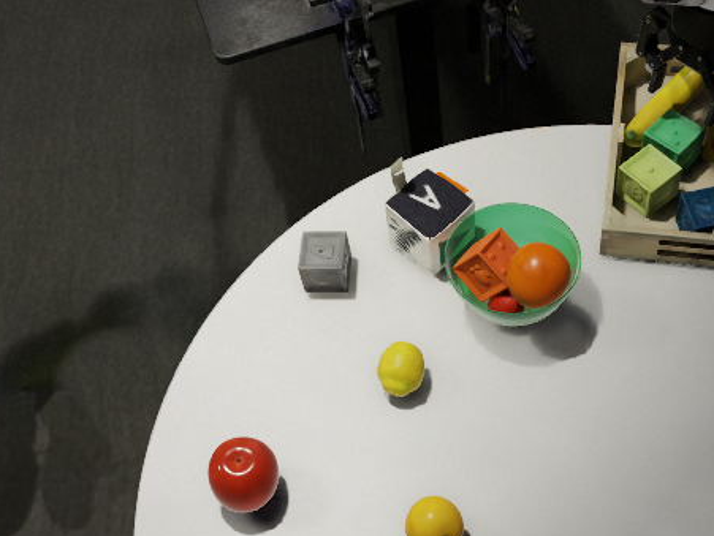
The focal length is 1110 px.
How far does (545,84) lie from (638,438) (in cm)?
142.1

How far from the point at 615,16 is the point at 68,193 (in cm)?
131.7

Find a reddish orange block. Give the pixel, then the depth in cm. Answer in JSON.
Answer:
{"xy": [494, 263], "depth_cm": 124.7}

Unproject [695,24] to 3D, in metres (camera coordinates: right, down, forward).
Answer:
(0.362, -0.261, 1.180)

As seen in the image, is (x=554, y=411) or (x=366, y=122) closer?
(x=554, y=411)

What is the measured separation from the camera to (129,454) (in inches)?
82.13

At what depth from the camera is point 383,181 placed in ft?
4.690

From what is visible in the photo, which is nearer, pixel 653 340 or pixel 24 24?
pixel 653 340

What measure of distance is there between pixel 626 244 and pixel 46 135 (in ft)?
5.486

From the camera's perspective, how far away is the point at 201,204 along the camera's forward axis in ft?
7.890

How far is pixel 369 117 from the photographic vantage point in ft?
5.040

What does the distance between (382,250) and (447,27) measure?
1374 millimetres

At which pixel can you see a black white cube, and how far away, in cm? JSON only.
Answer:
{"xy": [432, 220], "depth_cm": 128.9}

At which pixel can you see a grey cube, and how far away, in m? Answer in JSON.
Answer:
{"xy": [326, 260], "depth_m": 1.310}

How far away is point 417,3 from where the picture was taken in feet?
5.052

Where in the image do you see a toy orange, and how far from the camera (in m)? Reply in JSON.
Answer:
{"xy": [529, 280], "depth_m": 1.188}

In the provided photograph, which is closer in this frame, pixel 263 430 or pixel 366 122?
pixel 263 430

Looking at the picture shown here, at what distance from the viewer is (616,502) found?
1160mm

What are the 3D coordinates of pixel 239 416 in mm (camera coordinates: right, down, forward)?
(-134, 171, 1267)

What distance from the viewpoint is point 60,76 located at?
8.801 ft

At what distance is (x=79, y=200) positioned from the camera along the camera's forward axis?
245.5 centimetres
